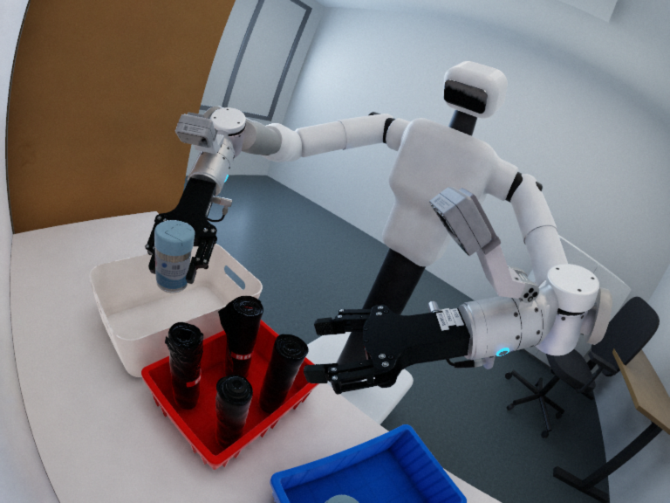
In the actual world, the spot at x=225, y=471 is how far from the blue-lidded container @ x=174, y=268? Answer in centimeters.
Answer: Around 29.0 centimetres, point to point.
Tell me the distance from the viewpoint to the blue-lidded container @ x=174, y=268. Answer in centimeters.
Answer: It's roughly 30.4 centimetres from the lens.
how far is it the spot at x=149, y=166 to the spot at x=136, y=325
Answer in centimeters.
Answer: Close to 56.3 centimetres.
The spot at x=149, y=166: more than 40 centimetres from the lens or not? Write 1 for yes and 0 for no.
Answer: 1
